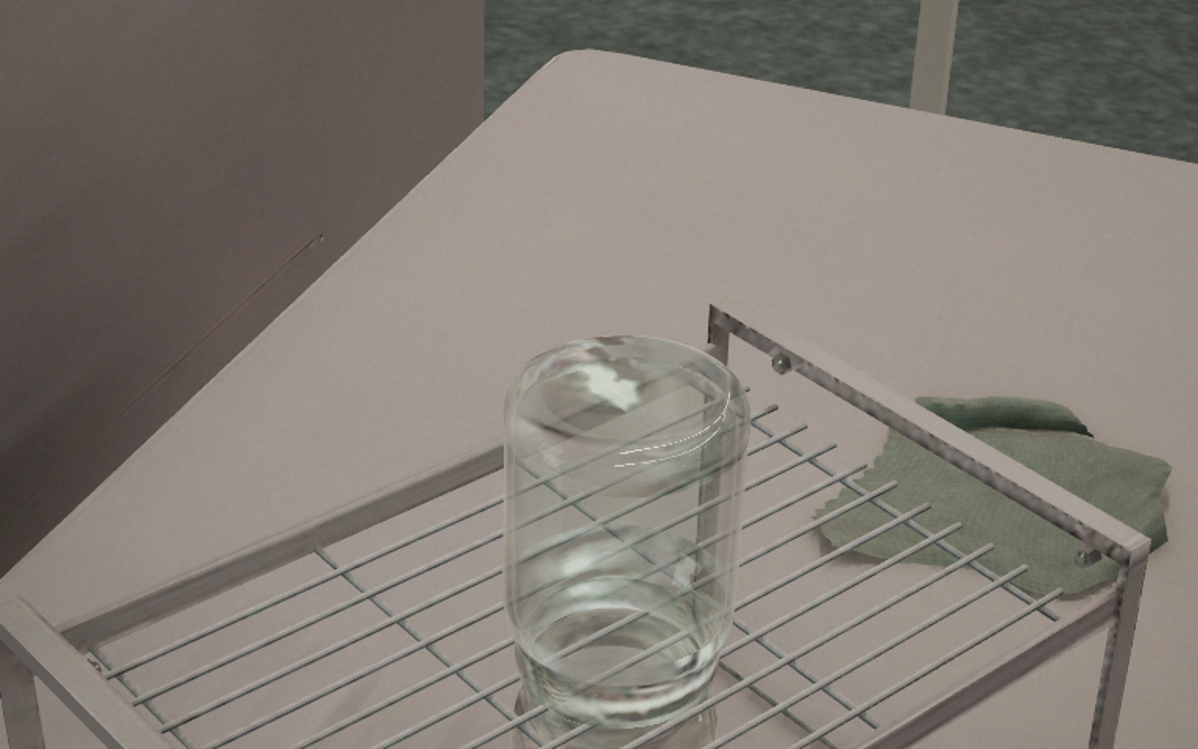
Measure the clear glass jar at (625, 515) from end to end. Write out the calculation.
Physical size: about 12.8 cm
Edges: (623, 728), (627, 335)
Size in pixels = sqrt((627 - 623)^2 + (728 - 335)^2) = 393 px
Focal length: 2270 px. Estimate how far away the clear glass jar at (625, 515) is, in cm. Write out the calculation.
Distance from the camera = focal length * physical size / size in pixels = 2270 * 12.8 / 393 = 73.9 cm
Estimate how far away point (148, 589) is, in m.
0.787
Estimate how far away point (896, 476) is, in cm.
113.8
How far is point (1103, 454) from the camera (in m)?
1.132
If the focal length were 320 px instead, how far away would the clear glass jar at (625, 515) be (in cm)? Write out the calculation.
Distance from the camera = focal length * physical size / size in pixels = 320 * 12.8 / 393 = 10.4 cm
